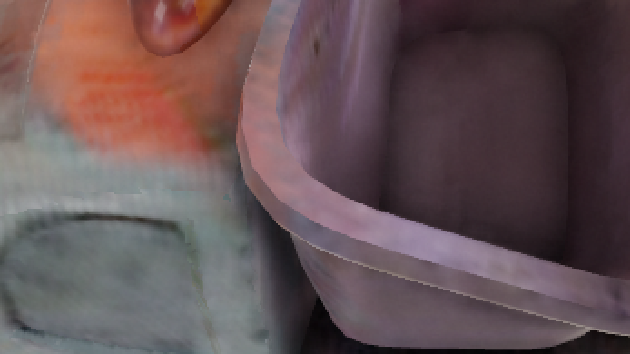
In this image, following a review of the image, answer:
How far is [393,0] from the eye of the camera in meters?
0.065

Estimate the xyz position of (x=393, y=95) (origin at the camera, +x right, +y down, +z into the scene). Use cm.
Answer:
(0.6, -0.7, 6.5)

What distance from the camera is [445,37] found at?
67 millimetres

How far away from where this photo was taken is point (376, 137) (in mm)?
61

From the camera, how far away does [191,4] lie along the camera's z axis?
1.61 inches

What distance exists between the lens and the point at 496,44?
2.65 inches

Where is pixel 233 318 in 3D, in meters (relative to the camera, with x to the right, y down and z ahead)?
(-0.005, 0.009, 0.048)

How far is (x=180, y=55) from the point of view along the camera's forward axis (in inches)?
1.68

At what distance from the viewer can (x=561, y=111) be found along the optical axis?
0.211ft

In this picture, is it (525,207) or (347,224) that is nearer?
(347,224)

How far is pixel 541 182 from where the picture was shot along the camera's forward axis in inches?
2.42

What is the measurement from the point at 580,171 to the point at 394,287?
23mm

